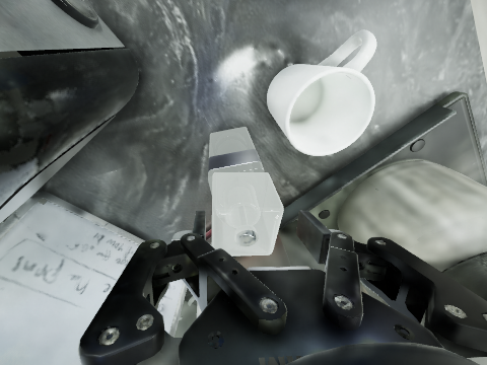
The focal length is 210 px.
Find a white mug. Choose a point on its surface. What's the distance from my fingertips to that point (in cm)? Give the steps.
Where the fingertips would meet: pixel (250, 217), depth: about 17.1 cm
White mug: pixel (327, 90), depth: about 22.1 cm
Forward = object depth - fingertip depth = 22.1 - 17.1 = 5.0 cm
Right of the fingertips: about 8.9 cm
Down from the fingertips: about -12.6 cm
Straight-line distance = sqrt(forward^2 + right^2 + down^2) = sqrt(5.0^2 + 8.9^2 + (-12.6)^2) = 16.2 cm
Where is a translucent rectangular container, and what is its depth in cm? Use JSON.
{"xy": [241, 152], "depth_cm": 19.5}
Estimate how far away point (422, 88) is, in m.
0.241
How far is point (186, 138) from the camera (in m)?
0.259
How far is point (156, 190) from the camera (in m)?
0.300
